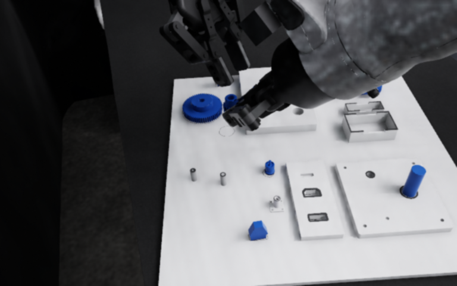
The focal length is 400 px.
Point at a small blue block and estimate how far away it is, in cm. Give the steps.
Location: (258, 226)
Edges: (248, 231), (266, 228)
Apparent size = √((266 − 248)² + (231 − 228)²) = 18 px
True size ≈ 2.1 cm
Depth = focal length × true size / apparent size = 400 × 2.1 / 18 = 46.7 cm
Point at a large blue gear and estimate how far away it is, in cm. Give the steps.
Location: (210, 107)
Edges: (182, 108), (222, 108)
Apparent size = 222 − 182 = 40 px
True size ≈ 6.3 cm
Depth = focal length × true size / apparent size = 400 × 6.3 / 40 = 63.0 cm
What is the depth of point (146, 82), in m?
0.709
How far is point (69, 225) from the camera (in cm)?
142.9
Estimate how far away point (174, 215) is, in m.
0.498
